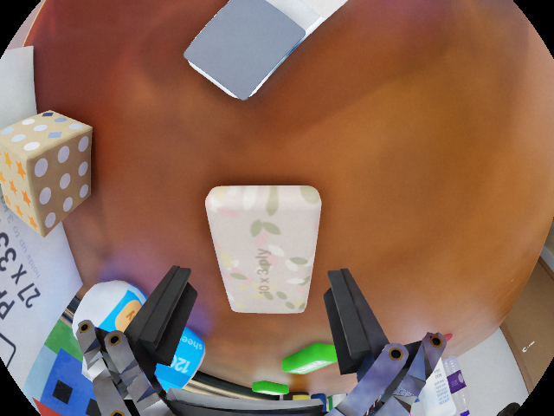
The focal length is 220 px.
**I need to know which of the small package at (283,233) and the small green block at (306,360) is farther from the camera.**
the small green block

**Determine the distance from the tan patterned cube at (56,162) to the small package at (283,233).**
13.8 cm

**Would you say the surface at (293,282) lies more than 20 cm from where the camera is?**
no

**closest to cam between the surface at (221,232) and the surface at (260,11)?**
the surface at (260,11)

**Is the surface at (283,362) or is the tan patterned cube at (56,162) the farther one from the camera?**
the surface at (283,362)

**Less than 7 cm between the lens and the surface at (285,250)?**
no

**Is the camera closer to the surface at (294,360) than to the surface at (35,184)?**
no

